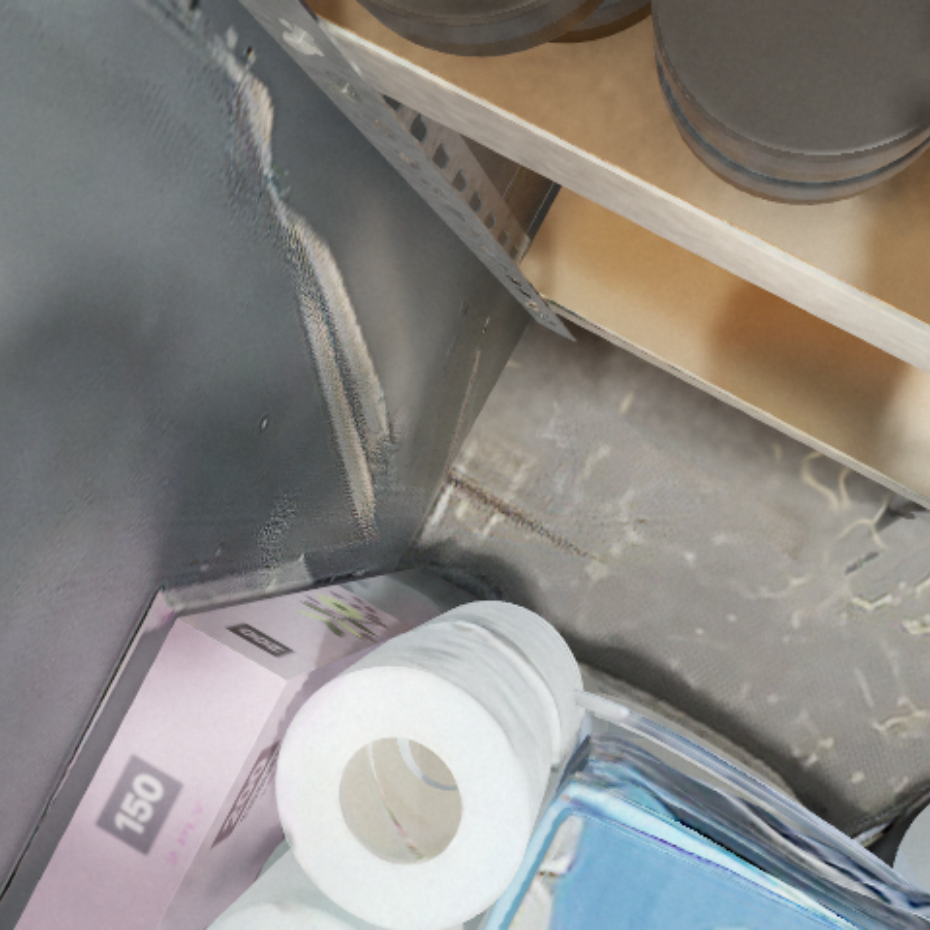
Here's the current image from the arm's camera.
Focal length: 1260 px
Input: Operator question: how far should I jog the arm left/right and up/down to center on pixel (x=229, y=729), in cm?
Output: Aiming the tool tip at pixel (x=229, y=729) without moving forward requires 12.8 centimeters to the left and 28.6 centimeters down.
Input: How much more must the gripper move forward for its fingers to be level with pixel (x=229, y=729), in cm?
Output: The gripper's remaining advance to be level with pixel (x=229, y=729) is 31.8 centimeters.
Input: In which direction and by how much should the end effector translate sideways to align with pixel (x=372, y=721), in cm?
Output: The TCP must translate sideways to align with pixel (x=372, y=721), by 6.7 centimeters to the left.
Input: How far left or right of the fingertips is pixel (x=390, y=698), in cm?
Output: For the fingers to line up with pixel (x=390, y=698), the hand should shift 6.0 centimeters to the left.
Input: Up or down, and how much, to bring the fingers in line with pixel (x=372, y=721) in the wrist camera picture, in cm?
Output: In end-effector coordinates, the vertical delta from the gripper's pointing axis to pixel (x=372, y=721) is 27.3 centimeters down.
